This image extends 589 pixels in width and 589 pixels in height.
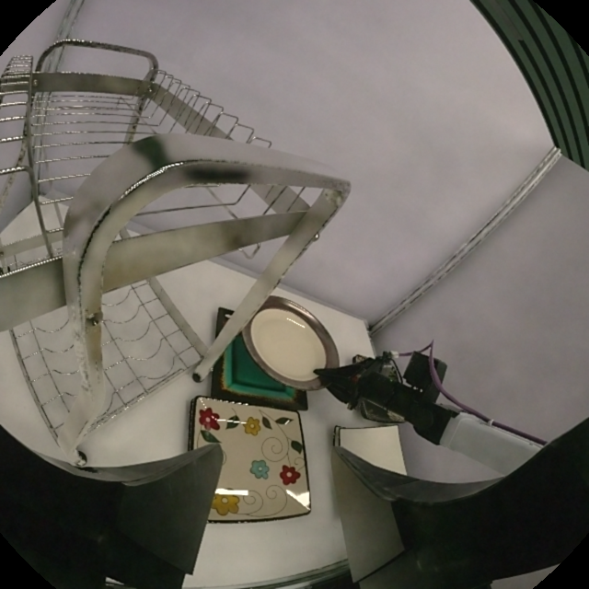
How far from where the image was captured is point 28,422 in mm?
204

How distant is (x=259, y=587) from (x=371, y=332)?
861mm

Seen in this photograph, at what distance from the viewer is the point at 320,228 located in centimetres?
22.1

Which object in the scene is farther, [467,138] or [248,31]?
[467,138]

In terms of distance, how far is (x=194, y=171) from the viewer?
0.065 meters

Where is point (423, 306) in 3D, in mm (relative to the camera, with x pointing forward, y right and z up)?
(795, 430, -41)

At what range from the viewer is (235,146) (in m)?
0.085

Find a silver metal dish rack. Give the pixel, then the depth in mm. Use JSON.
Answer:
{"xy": [94, 206], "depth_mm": 51}

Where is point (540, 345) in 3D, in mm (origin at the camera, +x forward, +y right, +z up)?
(421, 594, -123)

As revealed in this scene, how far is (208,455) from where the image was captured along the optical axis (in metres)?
0.091

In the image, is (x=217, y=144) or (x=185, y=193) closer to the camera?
(x=217, y=144)

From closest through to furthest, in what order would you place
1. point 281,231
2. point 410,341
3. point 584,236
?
point 281,231, point 584,236, point 410,341

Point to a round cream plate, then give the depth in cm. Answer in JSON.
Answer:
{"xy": [294, 344], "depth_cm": 52.3}

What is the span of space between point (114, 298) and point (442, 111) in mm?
805

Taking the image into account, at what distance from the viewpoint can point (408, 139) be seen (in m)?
0.477

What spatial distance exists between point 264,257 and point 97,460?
1.985 feet

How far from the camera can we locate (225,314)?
1.797 ft

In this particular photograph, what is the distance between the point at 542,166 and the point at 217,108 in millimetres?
912

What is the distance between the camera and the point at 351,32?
309mm
